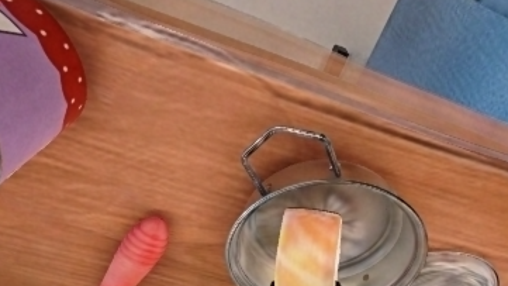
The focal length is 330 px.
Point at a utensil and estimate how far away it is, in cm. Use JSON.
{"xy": [132, 264], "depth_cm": 19.0}
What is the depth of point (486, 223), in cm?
19.1
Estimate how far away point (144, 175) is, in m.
0.171
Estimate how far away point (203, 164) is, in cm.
16.7
